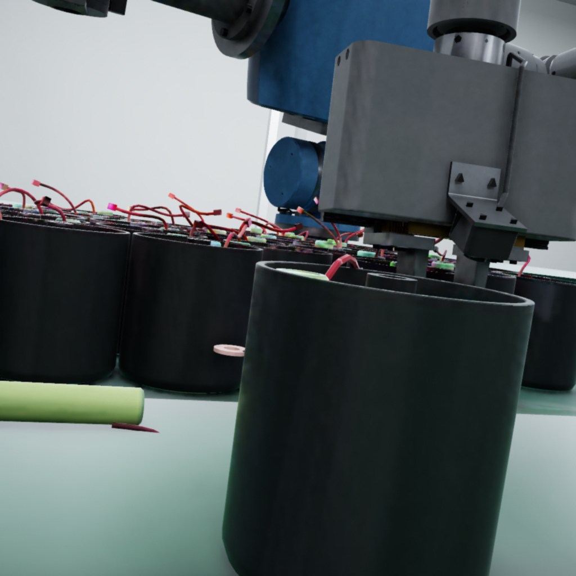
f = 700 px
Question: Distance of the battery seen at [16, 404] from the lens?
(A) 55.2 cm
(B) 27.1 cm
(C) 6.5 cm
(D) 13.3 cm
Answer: B

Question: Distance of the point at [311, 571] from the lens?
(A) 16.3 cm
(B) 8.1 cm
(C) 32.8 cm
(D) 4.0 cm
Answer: A

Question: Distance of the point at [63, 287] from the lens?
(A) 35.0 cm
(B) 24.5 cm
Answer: A

